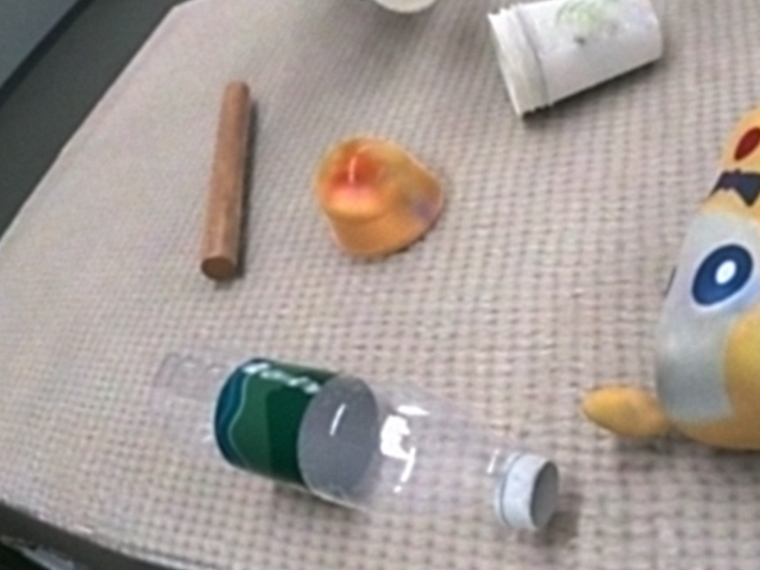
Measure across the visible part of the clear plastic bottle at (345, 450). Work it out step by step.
Real span ≈ 5.8 cm
Edges: (333, 501), (364, 376)
Span in the image = √((364 − 333)² + (501 − 376)²) = 129 px
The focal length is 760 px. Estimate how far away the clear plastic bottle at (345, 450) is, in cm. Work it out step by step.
Distance from the camera = focal length × real span ÷ span in the image = 760 × 5.8 ÷ 129 = 34.2 cm
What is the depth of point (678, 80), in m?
0.478
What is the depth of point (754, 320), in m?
0.239
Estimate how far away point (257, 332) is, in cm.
47.0
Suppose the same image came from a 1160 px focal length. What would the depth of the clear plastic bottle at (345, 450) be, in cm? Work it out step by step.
Distance from the camera = focal length × real span ÷ span in the image = 1160 × 5.8 ÷ 129 = 52.2 cm
